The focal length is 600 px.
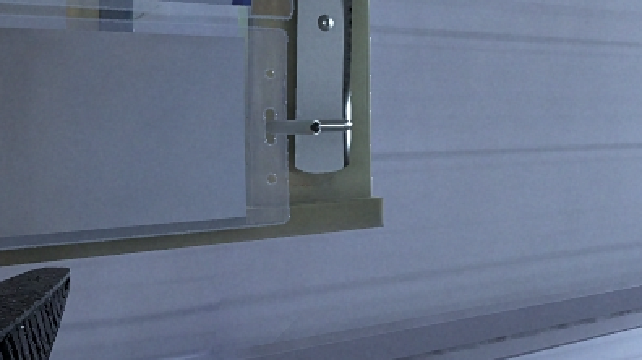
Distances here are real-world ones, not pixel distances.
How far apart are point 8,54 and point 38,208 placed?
0.165 ft

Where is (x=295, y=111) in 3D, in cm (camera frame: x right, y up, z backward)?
(-1.1, 2.9, -25.0)

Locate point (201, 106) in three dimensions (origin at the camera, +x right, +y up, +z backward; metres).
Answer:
(-0.044, 0.027, -0.214)

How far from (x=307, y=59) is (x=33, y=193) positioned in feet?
0.378

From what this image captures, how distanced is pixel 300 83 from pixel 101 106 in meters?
0.081

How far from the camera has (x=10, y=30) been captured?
0.182m

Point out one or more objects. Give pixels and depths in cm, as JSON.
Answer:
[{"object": "id card", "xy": [193, 102], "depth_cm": 21.3}]

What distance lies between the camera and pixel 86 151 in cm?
19.8

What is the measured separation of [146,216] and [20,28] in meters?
0.074

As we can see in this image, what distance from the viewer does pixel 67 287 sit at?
6.99 inches

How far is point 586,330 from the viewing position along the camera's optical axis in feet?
2.800

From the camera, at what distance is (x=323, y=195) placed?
0.259m

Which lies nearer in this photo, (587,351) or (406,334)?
(406,334)

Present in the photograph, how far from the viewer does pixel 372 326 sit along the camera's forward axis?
0.706m

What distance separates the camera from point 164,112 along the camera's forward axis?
208 millimetres

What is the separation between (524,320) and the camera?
80.5 centimetres
